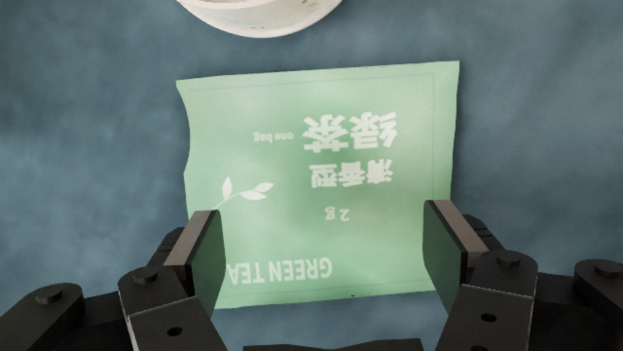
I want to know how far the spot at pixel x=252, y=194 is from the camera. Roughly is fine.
around 0.18 meters
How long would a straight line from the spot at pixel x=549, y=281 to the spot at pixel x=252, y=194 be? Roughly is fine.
around 0.11 meters
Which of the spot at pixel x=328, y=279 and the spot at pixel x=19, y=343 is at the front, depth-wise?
the spot at pixel x=19, y=343
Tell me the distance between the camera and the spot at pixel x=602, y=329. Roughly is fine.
around 0.10 meters
